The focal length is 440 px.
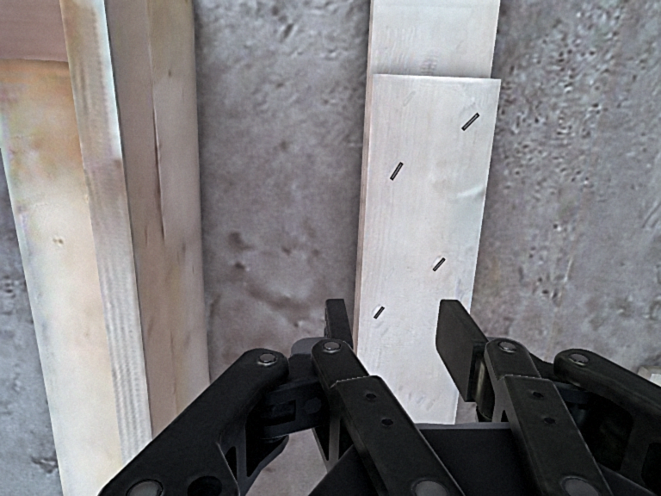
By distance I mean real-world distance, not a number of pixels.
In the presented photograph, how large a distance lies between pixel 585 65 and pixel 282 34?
20.3cm

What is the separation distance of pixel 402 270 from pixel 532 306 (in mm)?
124

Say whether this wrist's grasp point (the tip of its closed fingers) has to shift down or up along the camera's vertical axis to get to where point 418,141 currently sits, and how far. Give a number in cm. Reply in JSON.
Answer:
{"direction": "up", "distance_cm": 9.3}

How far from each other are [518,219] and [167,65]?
0.252 metres

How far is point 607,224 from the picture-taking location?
323mm

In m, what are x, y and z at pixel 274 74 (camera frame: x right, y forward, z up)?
(-0.036, 0.287, 0.114)

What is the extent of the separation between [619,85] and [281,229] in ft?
0.824

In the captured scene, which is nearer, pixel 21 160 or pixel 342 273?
pixel 21 160

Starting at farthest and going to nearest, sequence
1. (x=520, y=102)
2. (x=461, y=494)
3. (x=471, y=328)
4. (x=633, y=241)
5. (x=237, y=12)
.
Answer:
(x=633, y=241) > (x=520, y=102) > (x=237, y=12) > (x=471, y=328) > (x=461, y=494)

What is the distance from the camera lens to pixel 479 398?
0.435 feet

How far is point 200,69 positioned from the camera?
284 millimetres

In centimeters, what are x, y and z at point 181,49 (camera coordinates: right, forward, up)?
(-8.6, 25.2, 11.4)

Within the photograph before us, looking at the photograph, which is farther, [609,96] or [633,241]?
[633,241]

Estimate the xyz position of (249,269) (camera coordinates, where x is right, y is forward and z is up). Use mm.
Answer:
(-60, 321, -15)

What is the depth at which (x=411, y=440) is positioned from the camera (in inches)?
3.24

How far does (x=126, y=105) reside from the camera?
17.8 cm

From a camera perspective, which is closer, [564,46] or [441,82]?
[441,82]

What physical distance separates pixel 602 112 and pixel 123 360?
1.092 feet

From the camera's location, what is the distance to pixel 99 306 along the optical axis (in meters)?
0.281

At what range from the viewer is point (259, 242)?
12.44 inches

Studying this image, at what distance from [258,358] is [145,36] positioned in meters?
0.162

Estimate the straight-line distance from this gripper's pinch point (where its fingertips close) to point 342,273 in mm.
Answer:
153

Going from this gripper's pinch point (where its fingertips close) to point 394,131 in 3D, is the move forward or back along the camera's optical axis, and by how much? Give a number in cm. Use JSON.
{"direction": "forward", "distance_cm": 9.0}

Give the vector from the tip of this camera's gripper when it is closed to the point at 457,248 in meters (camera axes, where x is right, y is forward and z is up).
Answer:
(0.060, 0.112, 0.028)

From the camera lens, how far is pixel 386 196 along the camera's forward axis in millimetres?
274

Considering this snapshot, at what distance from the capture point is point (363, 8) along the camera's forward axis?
0.279m

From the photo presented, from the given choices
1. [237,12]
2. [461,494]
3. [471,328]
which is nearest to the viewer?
[461,494]
